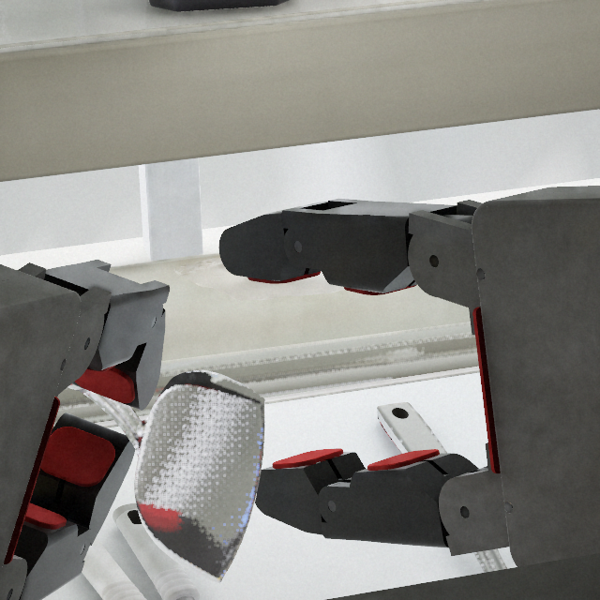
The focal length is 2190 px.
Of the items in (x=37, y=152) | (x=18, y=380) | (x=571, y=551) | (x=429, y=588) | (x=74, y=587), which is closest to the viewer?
(x=429, y=588)

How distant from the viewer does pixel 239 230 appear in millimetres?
1126

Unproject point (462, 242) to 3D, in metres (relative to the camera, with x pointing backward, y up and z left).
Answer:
(-1.005, 0.026, -0.075)

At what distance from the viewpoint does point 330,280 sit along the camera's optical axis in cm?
107.9

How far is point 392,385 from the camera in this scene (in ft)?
4.781

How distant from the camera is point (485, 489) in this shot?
102.5cm

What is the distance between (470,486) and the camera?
103.2 cm

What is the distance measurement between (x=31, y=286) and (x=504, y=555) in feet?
1.469

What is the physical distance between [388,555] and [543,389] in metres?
0.306

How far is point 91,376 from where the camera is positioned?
3.552 ft

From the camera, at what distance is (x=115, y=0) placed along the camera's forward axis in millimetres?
840

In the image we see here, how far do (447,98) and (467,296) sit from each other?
18.9cm

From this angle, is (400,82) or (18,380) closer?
(400,82)

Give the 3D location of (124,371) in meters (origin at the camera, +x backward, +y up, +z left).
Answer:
(-1.070, -0.035, 0.086)

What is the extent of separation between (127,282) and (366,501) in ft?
0.544

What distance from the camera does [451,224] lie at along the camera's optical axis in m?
1.010

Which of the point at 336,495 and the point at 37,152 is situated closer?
the point at 37,152
